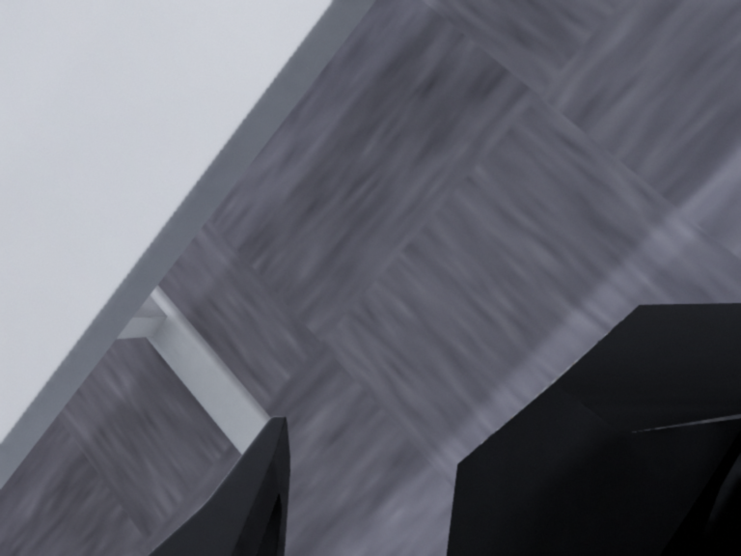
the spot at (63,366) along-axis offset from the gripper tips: 141 mm
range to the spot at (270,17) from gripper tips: 198 mm
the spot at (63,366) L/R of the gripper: left
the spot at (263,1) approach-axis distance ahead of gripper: 192 mm
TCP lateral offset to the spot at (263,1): left by 54 mm
